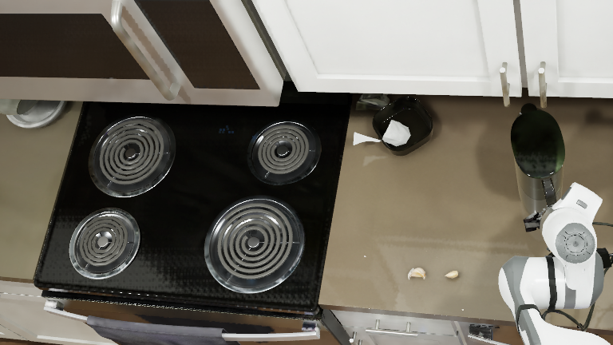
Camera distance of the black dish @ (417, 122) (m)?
Approx. 2.44 metres.

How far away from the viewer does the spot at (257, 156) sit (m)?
Approx. 2.54 metres.

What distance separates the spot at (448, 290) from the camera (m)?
Approx. 2.25 metres.

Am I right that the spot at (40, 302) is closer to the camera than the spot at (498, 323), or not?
No.

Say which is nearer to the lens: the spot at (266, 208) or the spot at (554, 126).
The spot at (554, 126).

